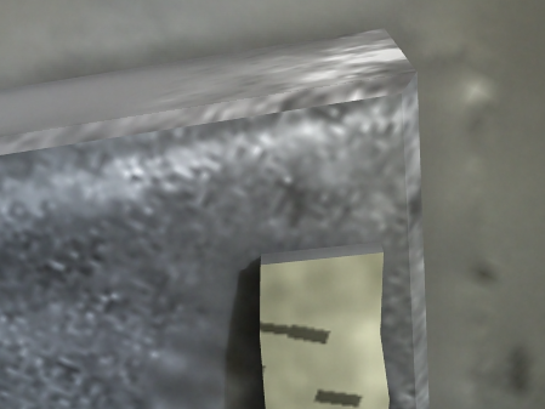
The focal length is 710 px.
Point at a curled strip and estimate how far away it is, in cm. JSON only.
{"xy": [313, 293], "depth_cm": 9.1}
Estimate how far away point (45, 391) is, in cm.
10.2
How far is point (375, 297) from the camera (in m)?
0.091
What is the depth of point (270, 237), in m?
0.092
